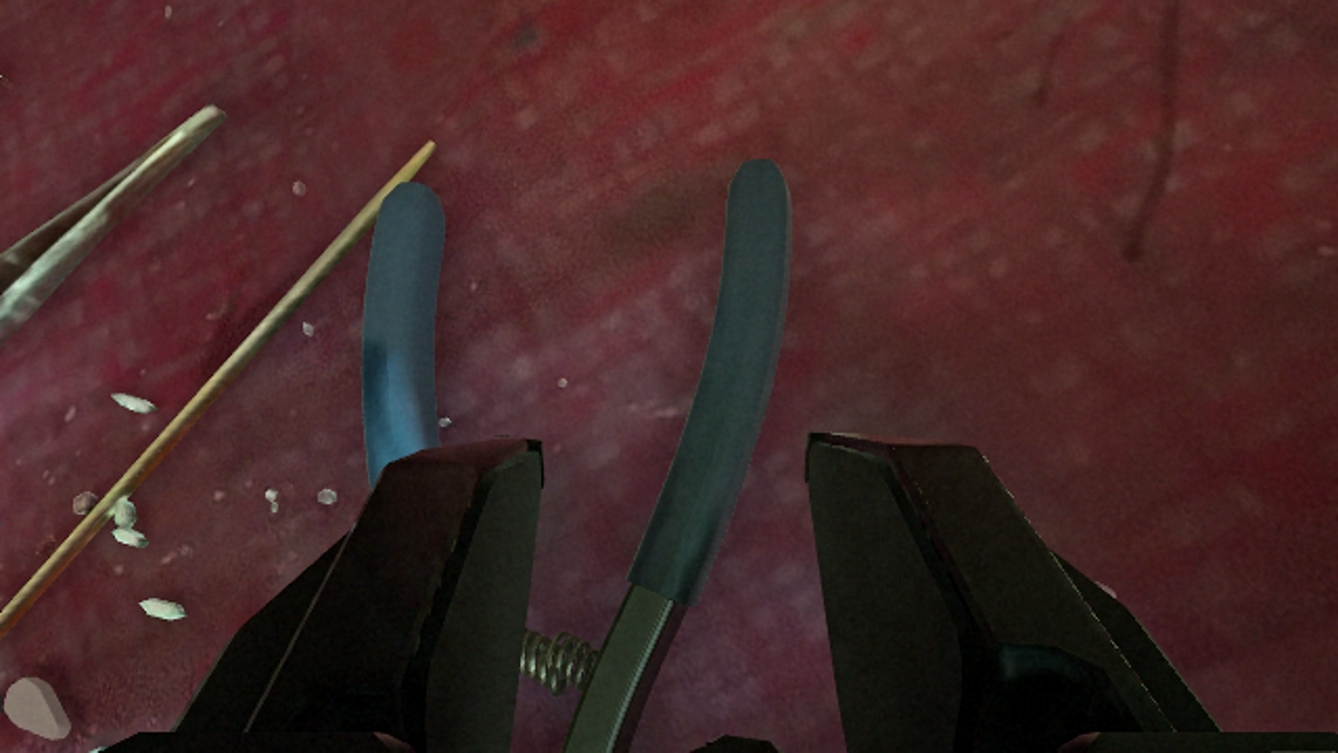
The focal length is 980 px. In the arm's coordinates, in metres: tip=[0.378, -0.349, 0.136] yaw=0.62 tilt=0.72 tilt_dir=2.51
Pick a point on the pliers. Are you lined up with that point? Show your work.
Pliers: pixel (709, 431)
Where the gripper would land, going straight down: (792, 540)
Offset right in the picture ≈ -0.012 m
Offset up in the picture ≈ 0.018 m
Picture right, in the arm's axes = (cos(yaw), sin(yaw)) = (cos(0.62), sin(0.62)) = (0.814, 0.581)
Picture up, in the arm's axes = (-sin(yaw), cos(yaw)) = (-0.581, 0.814)
Move = offset right · picture right + offset up · picture up = -0.012 · (0.814, 0.581) + 0.018 · (-0.581, 0.814) = (-0.020, 0.008) m
Target = tip + move = (0.378, -0.349) + (-0.020, 0.008) = (0.358, -0.341) m
Distance to move = √((-0.020)² + 0.008²) = 0.022 m
Lined up (within 0.02 m)? 0.022 ≥ 0.02, so no
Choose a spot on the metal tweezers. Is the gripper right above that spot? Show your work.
Metal tweezers: pixel (21, 266)
Where the gripper would land, going straight down: (792, 540)
Offset right in the picture ≈ -0.192 m
Offset up in the picture ≈ 0.075 m
Picture right, in the arm's axes = (cos(yaw), sin(yaw)) = (cos(0.62), sin(0.62)) = (0.814, 0.581)
Picture up, in the arm's axes = (-sin(yaw), cos(yaw)) = (-0.581, 0.814)
Move = offset right · picture right + offset up · picture up = -0.192 · (0.814, 0.581) + 0.075 · (-0.581, 0.814) = (-0.200, -0.051) m
Target = tip + move = (0.378, -0.349) + (-0.200, -0.051) = (0.178, -0.400) m
Distance to move = √((-0.200)² + (-0.051)²) = 0.206 m
Lined up (within 0.02 m)? 0.206 ≥ 0.02, so no
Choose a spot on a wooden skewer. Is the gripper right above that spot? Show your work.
Wooden skewer: pixel (53, 563)
Where the gripper would land, going straight down: (792, 540)
Offset right in the picture ≈ -0.163 m
Offset up in the picture ≈ 0.000 m
Picture right, in the arm's axes = (cos(yaw), sin(yaw)) = (cos(0.62), sin(0.62)) = (0.814, 0.581)
Picture up, in the arm's axes = (-sin(yaw), cos(yaw)) = (-0.581, 0.814)
Move = offset right · picture right + offset up · picture up = -0.163 · (0.814, 0.581) + 0.000 · (-0.581, 0.814) = (-0.133, -0.095) m
Target = tip + move = (0.378, -0.349) + (-0.133, -0.095) = (0.245, -0.444) m
Distance to move = √((-0.133)² + (-0.095)²) = 0.163 m
Lined up (within 0.02 m)? 0.163 ≥ 0.02, so no
